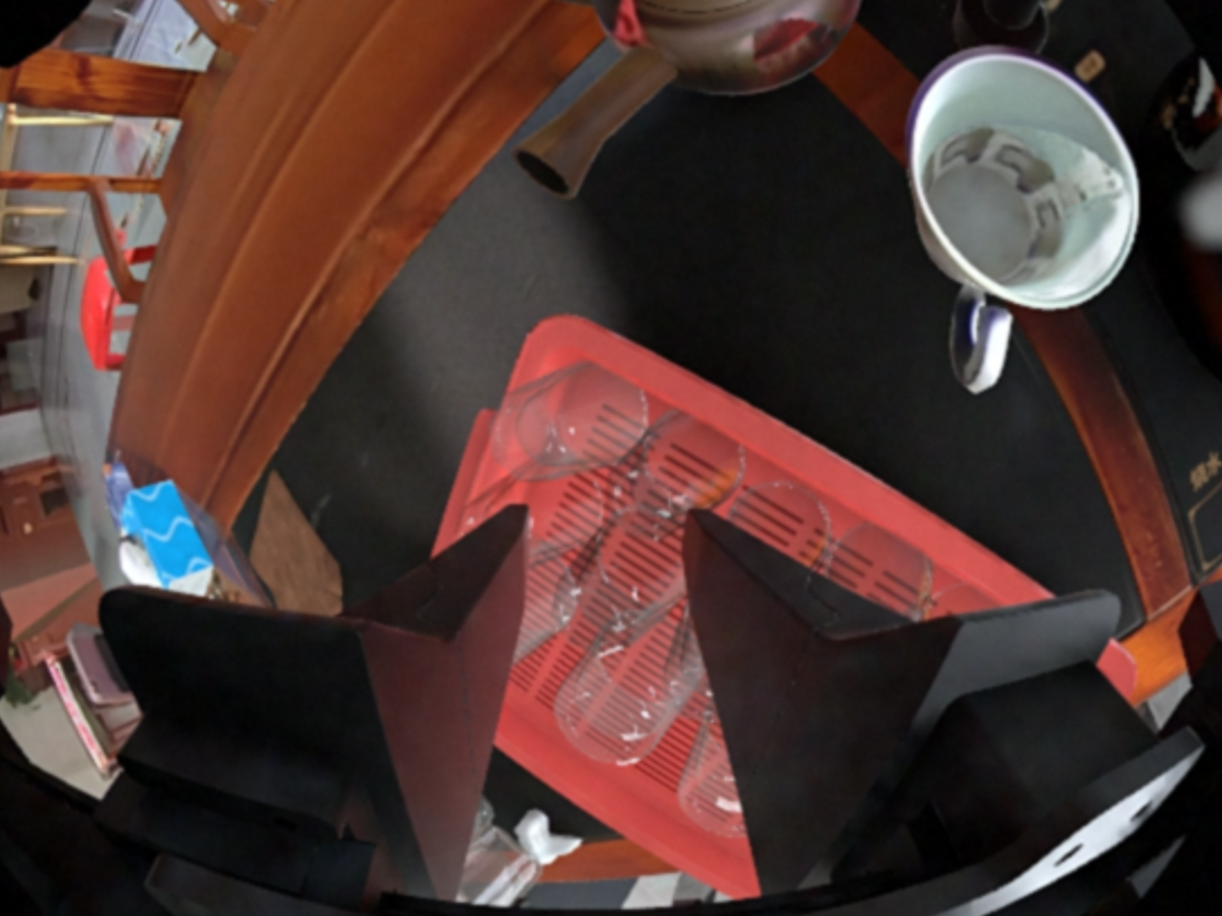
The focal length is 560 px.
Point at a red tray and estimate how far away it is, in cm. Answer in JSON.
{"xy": [707, 401], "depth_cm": 19.7}
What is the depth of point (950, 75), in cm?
11.0
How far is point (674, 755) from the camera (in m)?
0.26
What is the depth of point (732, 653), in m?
0.08
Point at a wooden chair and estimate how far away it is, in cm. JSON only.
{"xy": [106, 84], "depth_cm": 75.1}
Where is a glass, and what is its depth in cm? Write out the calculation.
Location: (532, 439)
Endpoints: (556, 371), (579, 472)
Size in pixels = sqrt((579 - 556)^2 + (472 - 371)^2) = 104 px
Physical size ≈ 3.8 cm
Depth = focal length * physical size / size in pixels = 560 * 3.8 / 104 = 20.5 cm
